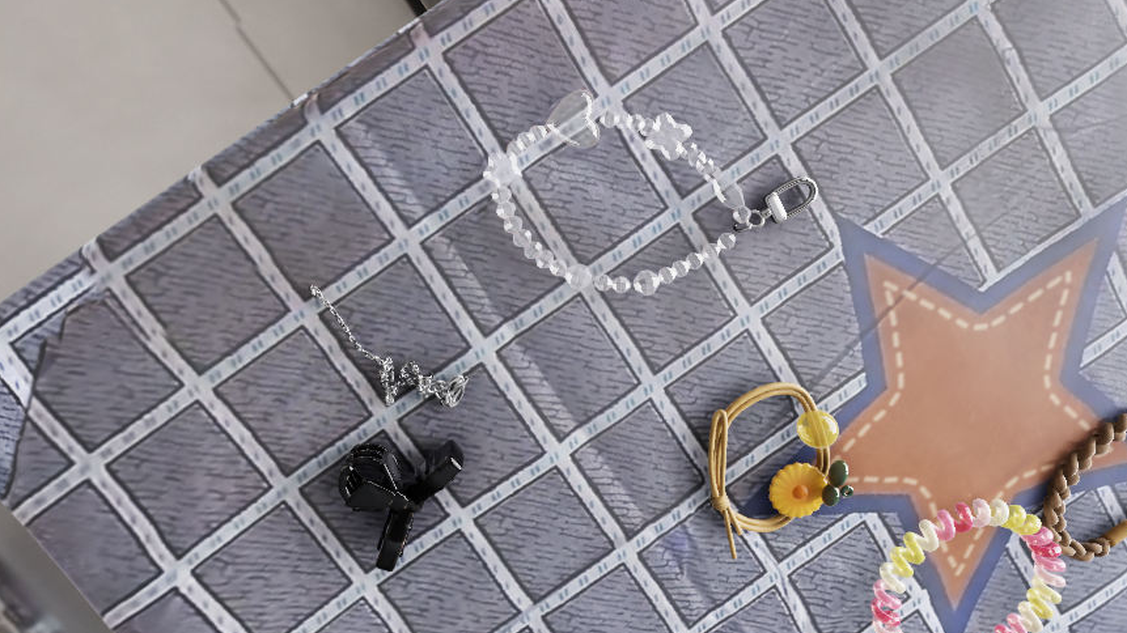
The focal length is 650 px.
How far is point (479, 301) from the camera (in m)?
0.213
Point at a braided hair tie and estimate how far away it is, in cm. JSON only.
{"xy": [1110, 536], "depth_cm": 23.9}
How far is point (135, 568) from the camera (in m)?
0.211
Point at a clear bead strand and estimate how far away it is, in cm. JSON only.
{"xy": [583, 130], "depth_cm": 20.2}
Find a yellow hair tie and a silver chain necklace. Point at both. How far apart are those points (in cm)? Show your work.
Yellow hair tie: at (795, 484), depth ≈ 22.1 cm
Silver chain necklace: at (416, 373), depth ≈ 20.9 cm
Offset in the image plane ≈ 13.4 cm
Depth offset = 22.1 − 20.9 = 1.2 cm
Distance = √(offset in the image plane² + depth offset²) = √(13.4² + 1.2²) = 13.5 cm
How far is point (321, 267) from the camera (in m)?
0.206
